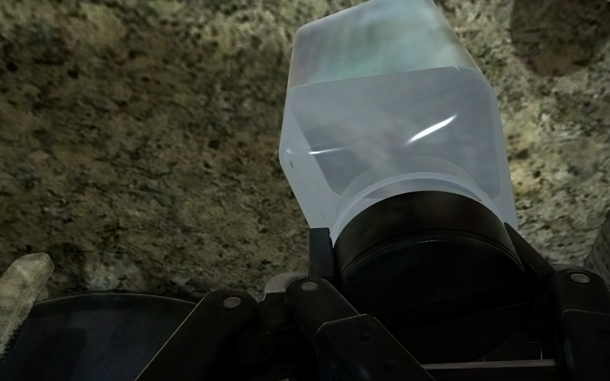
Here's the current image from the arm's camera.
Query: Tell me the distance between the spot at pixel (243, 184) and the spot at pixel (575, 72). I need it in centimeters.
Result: 23.3 cm or so.
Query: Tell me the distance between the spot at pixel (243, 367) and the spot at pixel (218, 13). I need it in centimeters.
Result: 23.3 cm or so.
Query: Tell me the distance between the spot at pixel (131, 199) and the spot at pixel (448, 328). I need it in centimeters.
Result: 28.4 cm or so.
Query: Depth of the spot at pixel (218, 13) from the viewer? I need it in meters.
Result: The spot at pixel (218, 13) sits about 0.291 m away.
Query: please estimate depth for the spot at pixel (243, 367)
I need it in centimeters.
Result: It's about 11.3 cm away.
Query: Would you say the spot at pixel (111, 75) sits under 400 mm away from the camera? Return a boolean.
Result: true
